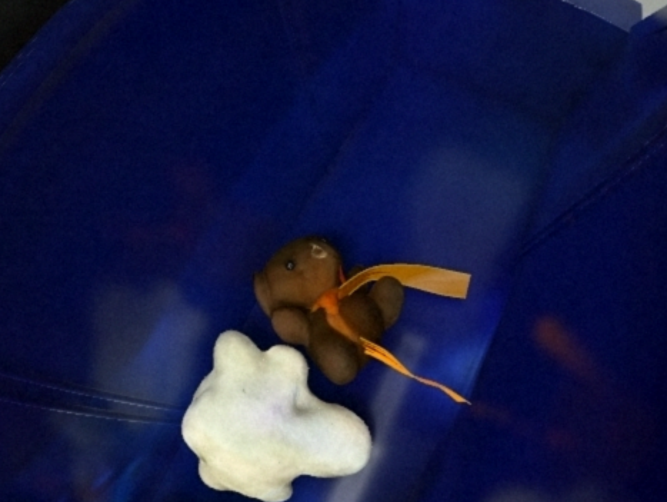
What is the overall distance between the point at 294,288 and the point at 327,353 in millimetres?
26

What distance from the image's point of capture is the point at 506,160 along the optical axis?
0.19 metres

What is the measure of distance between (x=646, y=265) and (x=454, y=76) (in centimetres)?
16.4

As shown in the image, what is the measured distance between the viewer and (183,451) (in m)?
0.15

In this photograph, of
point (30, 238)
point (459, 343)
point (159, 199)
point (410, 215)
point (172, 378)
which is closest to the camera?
point (30, 238)

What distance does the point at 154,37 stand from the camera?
0.261ft

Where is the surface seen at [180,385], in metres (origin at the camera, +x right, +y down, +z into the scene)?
(-0.056, 0.048, 0.145)

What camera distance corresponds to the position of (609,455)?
2.36 inches

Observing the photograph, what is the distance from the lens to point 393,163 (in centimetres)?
19.5

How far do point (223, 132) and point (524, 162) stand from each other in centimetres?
14.5

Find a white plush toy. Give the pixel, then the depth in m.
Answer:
(257,391), 0.137 m

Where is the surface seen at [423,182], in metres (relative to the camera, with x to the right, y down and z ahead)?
(0.040, -0.031, 0.191)

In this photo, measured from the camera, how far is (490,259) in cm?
17.6

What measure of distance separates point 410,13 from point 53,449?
8.92 inches

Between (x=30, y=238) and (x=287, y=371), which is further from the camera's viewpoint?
(x=287, y=371)

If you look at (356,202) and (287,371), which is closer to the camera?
(287,371)

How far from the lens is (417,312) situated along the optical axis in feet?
0.56

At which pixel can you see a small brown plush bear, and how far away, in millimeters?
[297,295], 149 millimeters

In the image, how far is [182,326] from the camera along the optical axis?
0.439 ft
